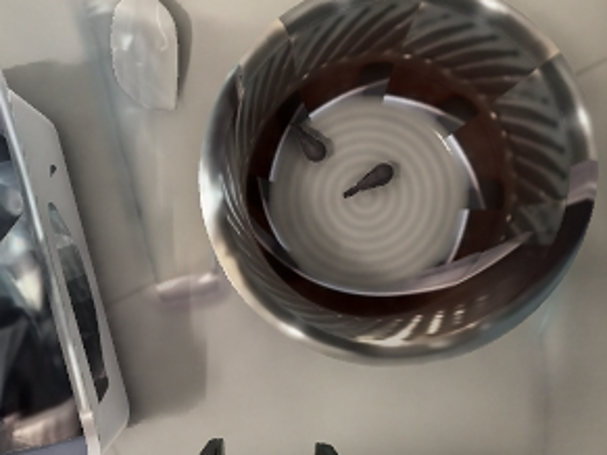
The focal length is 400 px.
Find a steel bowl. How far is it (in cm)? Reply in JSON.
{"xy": [443, 46], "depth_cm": 19.5}
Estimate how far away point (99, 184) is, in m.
0.249
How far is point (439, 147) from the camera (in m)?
0.231
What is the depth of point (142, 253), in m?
0.249
